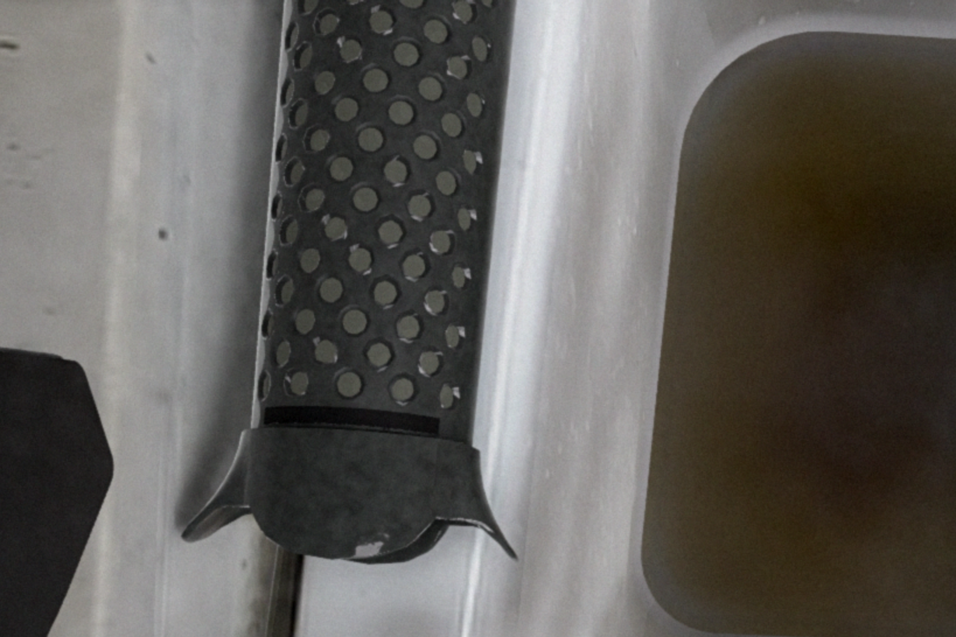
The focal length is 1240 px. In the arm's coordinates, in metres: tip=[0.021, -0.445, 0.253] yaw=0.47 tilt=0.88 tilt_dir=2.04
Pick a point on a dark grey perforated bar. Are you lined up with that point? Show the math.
Dark grey perforated bar: at (411, 159)
Where the gripper would land if lowered vertically: (563, 544)
Error right in the image ≈ -0.029 m
Error up in the image ≈ 0.067 m
Image right, in the arm's axes = (cos(yaw), sin(yaw)) = (cos(0.47), sin(0.47)) = (0.892, 0.453)
Image up, in the arm's axes = (-sin(yaw), cos(yaw)) = (-0.453, 0.892)
Move = error right * image right + error up * image up = -0.029 * (0.892, 0.453) + 0.067 * (-0.453, 0.892) = (-0.056, 0.047) m
New position = tip + move = (0.021, -0.445) + (-0.056, 0.047) = (-0.035, -0.398) m
Distance to move = sqrt((-0.056)^2 + 0.047^2) = 0.073 m
Lined up (within 0.02 m)? 0.073 >= 0.02, so no
